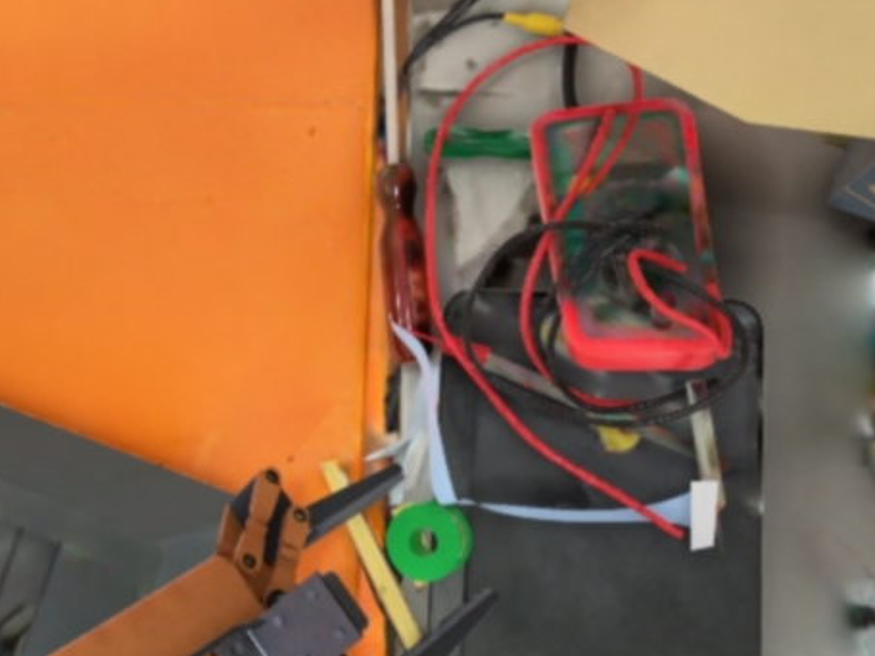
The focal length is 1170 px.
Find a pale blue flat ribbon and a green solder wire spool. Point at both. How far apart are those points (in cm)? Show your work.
Pale blue flat ribbon: pixel (703, 522), depth ≈ 50.6 cm
Green solder wire spool: pixel (407, 541), depth ≈ 52.8 cm
Gap in the image plane ≈ 12.6 cm
Depth gap = 52.8 − 50.6 = 2.2 cm
Distance = √(gap in the image plane² + depth gap²) = √(12.6² + 2.2²) = 12.8 cm
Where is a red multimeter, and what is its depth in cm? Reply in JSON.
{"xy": [645, 305], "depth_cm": 51.6}
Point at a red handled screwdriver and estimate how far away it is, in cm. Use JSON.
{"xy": [398, 275], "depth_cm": 60.1}
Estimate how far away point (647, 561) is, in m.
0.528
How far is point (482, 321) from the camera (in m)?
0.566
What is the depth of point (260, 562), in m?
0.444
